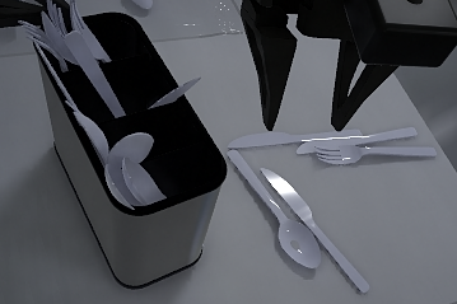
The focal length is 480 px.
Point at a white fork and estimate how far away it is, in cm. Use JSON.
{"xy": [353, 154], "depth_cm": 53.0}
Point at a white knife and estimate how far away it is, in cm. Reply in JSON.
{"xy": [281, 188], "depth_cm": 48.9}
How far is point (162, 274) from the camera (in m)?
0.41
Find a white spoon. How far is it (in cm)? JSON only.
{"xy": [134, 152], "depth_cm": 29.9}
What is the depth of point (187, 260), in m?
0.41
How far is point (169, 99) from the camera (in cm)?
34.7
